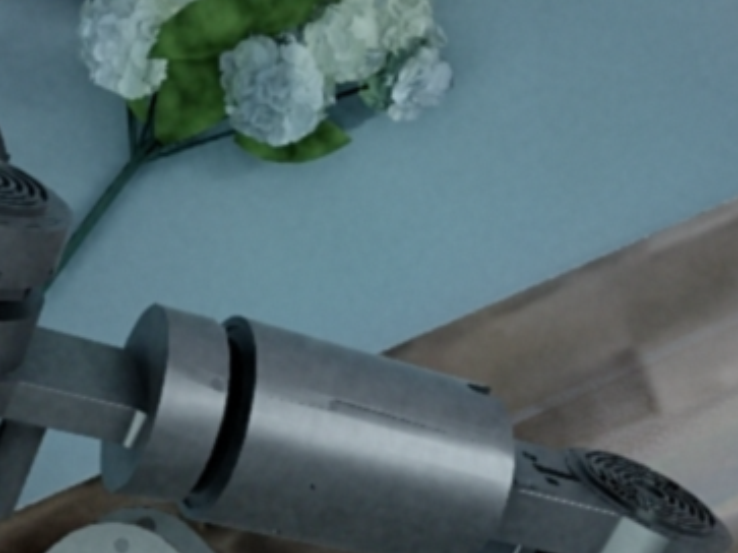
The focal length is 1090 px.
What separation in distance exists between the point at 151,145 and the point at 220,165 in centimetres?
4.3

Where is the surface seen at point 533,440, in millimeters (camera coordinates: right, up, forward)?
(207, -207, 1384)

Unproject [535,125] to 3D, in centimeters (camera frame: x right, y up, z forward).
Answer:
(9.7, 8.8, 66.0)

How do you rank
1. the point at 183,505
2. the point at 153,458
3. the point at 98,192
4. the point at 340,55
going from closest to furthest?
the point at 153,458 → the point at 183,505 → the point at 340,55 → the point at 98,192

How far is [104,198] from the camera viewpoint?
62.4 cm

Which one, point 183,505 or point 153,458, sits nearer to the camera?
point 153,458

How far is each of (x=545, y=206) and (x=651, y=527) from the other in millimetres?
320

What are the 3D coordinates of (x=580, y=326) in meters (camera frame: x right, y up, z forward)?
(0.267, -0.064, 1.406)

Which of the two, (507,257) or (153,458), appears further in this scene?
(507,257)

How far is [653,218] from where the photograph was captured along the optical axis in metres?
0.66

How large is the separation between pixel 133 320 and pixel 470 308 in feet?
0.65

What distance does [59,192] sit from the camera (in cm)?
63.5

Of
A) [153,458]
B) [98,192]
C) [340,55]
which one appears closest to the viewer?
[153,458]

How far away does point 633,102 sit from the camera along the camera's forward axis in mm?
666

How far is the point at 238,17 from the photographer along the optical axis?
576 mm

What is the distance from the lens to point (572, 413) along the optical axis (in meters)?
1.39

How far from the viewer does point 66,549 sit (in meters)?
0.92

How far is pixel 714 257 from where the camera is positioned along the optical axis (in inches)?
56.28

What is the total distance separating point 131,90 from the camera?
60.4cm

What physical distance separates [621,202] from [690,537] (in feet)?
1.06

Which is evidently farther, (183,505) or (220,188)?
(220,188)

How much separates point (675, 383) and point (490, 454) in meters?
1.14

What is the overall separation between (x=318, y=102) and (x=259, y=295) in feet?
0.42
